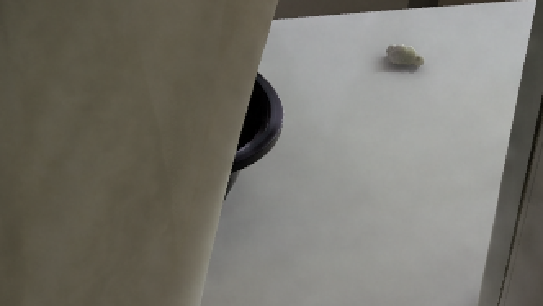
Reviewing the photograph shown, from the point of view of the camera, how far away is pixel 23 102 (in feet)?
1.969

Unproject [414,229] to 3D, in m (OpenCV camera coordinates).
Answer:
(0.075, 0.040, 0.989)

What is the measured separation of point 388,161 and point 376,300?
15.3cm

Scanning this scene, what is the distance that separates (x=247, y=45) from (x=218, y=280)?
0.990 ft

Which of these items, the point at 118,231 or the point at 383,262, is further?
the point at 383,262

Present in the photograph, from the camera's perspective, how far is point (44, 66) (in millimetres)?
594

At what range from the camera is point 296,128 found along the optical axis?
42.39 inches

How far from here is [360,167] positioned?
1.044 meters

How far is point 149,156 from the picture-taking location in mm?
623

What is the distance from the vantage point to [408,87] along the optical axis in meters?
1.149

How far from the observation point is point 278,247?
3.121 feet

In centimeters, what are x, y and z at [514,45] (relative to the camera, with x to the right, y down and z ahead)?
(15.9, -7.0, 123.3)

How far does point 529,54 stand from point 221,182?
0.203 metres

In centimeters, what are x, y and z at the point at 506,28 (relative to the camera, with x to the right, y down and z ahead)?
(15.6, -8.3, 125.6)

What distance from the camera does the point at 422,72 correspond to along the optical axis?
1172 mm

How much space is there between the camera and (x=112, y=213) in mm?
630

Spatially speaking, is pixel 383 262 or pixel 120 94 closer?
pixel 120 94

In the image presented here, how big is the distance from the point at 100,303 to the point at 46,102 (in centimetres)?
8.7

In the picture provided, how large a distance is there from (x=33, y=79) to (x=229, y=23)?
0.066m

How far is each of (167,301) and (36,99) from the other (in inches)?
4.68
